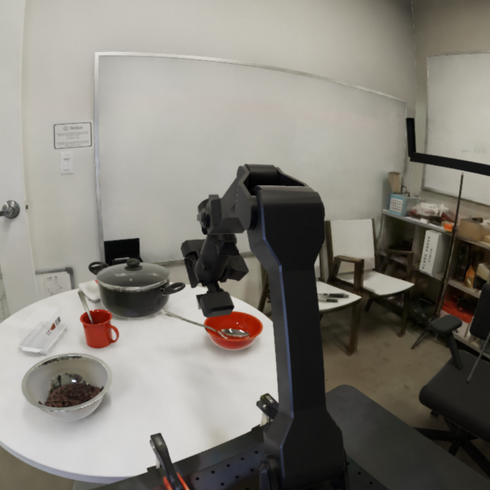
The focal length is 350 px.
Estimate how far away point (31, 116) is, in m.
1.571
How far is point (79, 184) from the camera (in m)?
1.779
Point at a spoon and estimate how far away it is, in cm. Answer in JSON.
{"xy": [228, 332], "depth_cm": 98.7}
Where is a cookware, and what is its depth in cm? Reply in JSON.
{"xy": [130, 271], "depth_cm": 110.6}
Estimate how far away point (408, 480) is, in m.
0.388
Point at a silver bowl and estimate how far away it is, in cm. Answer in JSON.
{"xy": [50, 371], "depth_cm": 73.6}
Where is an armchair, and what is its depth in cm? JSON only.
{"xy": [342, 240], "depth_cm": 238.3}
